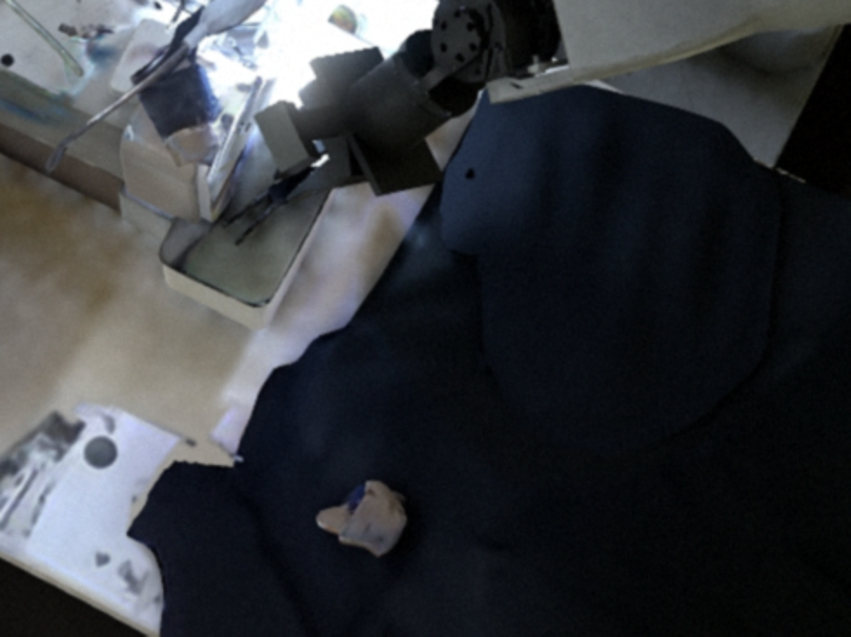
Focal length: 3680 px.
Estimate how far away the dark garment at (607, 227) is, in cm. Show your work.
Actual span ≈ 25.8 cm
Edge pixels: (584, 445), (622, 93)
Span in pixels = √((622 − 584)² + (445 − 93)²) = 354 px
Distance from the camera = focal length × actual span ÷ span in pixels = 3680 × 25.8 ÷ 354 = 268.2 cm
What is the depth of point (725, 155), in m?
2.591
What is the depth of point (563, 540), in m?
2.515
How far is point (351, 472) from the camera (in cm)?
254.3
